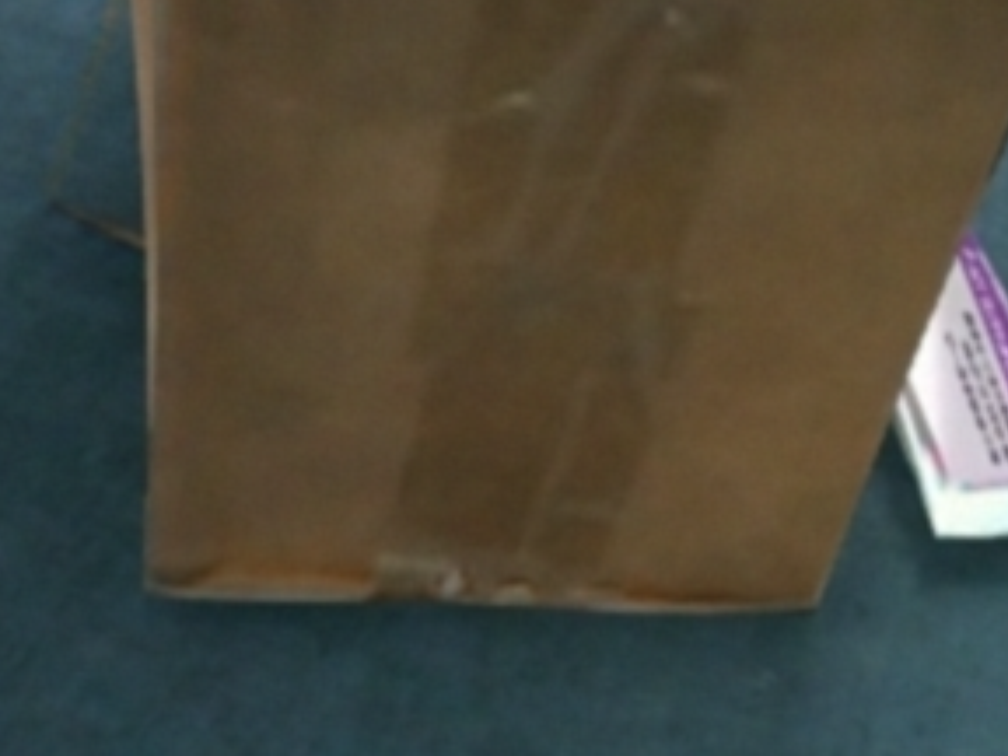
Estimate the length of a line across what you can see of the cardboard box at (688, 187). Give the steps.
True size ~ 13.0 cm
Endpoints: (144, 187), (986, 187)
Size in the image = 986 - 144 = 842 px
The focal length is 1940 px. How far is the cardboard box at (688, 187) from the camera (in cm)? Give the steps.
Depth = focal length * true size / size in the image = 1940 * 13.0 / 842 = 30.0 cm
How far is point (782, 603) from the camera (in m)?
0.388
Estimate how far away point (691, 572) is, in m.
0.374
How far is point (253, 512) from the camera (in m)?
0.343
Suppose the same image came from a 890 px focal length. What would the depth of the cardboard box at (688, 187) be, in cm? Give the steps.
Depth = focal length * true size / size in the image = 890 * 13.0 / 842 = 13.7 cm
